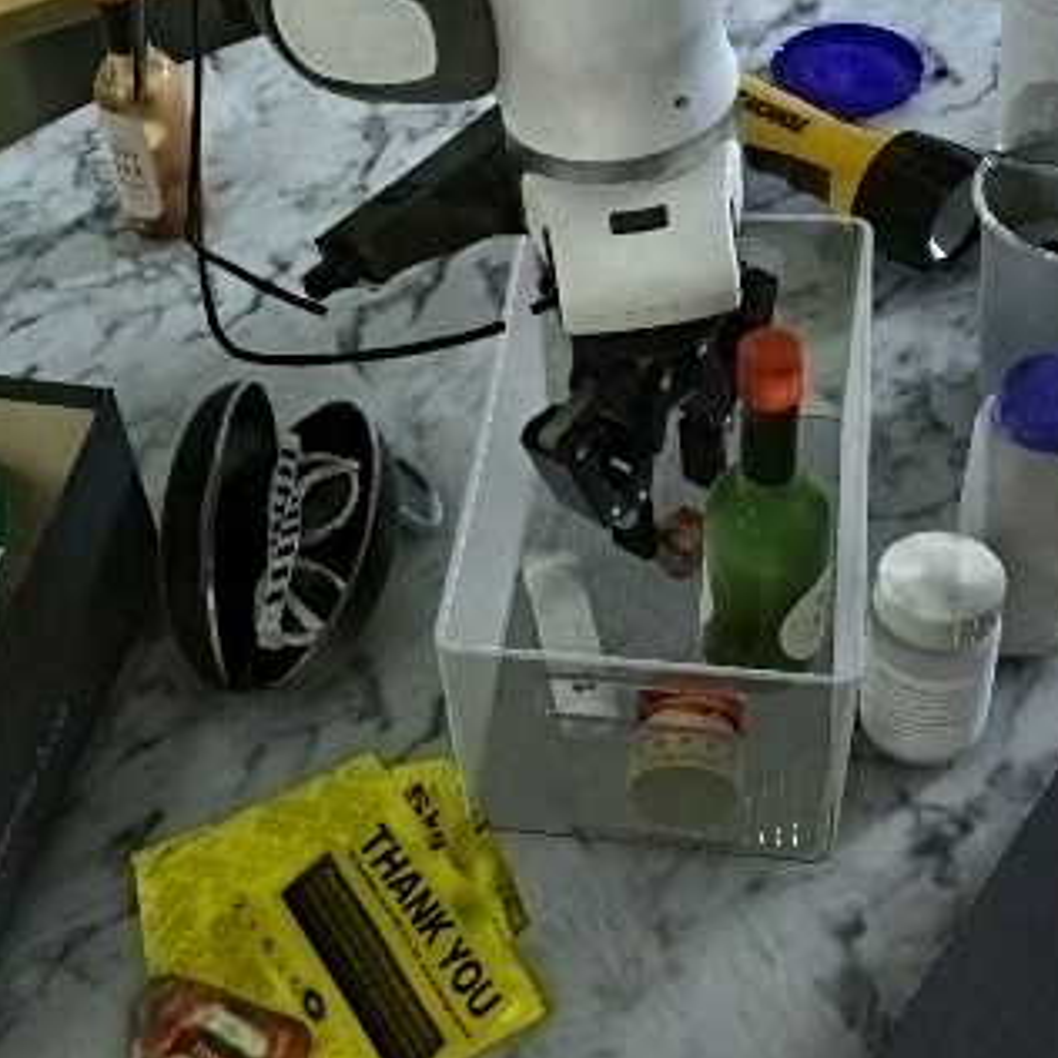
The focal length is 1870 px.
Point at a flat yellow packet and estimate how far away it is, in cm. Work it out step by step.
Position in the image: (433, 922)
Edges: (237, 996), (511, 879)
Size in the image = √((511 − 237)² + (996 − 879)²) = 298 px
Physical size ≈ 11.8 cm
Distance from the camera = focal length × physical size ÷ size in the image = 1870 × 11.8 ÷ 298 = 74.0 cm
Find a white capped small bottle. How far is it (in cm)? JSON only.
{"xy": [919, 711], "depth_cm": 73.8}
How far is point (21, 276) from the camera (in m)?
1.060
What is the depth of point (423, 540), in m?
0.886
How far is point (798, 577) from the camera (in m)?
0.739
